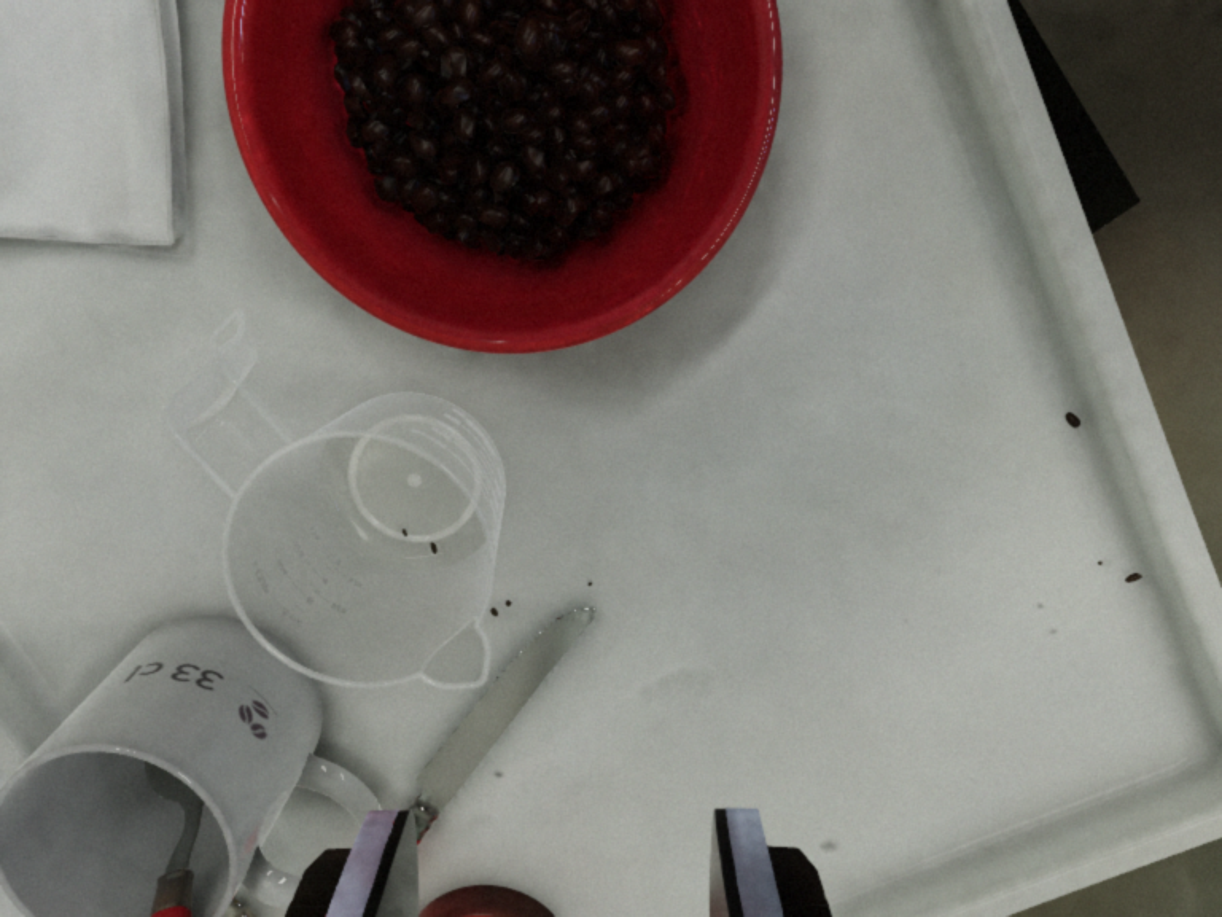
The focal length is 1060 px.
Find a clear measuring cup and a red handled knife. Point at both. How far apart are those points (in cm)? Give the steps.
Clear measuring cup: pixel (347, 543), depth ≈ 39.9 cm
Red handled knife: pixel (468, 736), depth ≈ 42.3 cm
Difference in the image plane ≈ 9.0 cm
Depth difference = 42.3 - 39.9 = 2.4 cm
Distance = sqrt(difference in the image plane^2 + depth difference^2) = sqrt(9.0^2 + 2.4^2) = 9.3 cm
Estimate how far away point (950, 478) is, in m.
0.394
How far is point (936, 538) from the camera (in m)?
0.401
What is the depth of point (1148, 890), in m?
1.297
